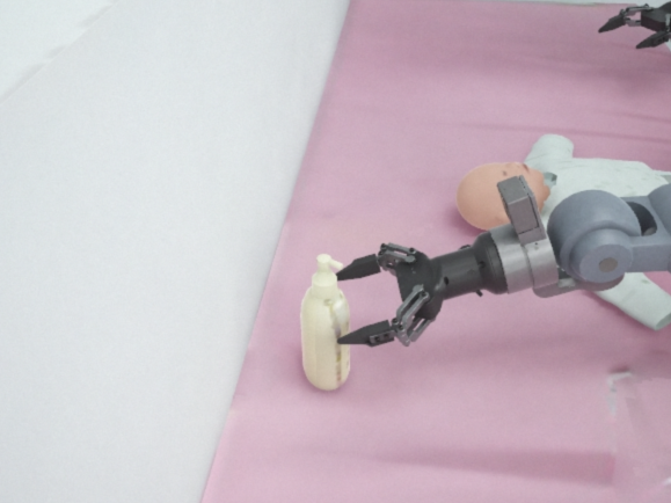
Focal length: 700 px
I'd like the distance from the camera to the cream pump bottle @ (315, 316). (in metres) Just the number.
0.763

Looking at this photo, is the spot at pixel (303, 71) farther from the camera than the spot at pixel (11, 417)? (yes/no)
Yes.

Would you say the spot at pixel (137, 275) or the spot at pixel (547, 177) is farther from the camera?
spot at pixel (547, 177)

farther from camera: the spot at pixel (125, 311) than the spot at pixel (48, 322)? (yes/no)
Yes.

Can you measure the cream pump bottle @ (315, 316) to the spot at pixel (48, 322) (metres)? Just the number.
0.412

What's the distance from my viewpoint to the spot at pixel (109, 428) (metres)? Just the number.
0.466

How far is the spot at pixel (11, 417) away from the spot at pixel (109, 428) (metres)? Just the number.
0.127

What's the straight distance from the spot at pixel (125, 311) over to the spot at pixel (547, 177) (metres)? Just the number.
0.769

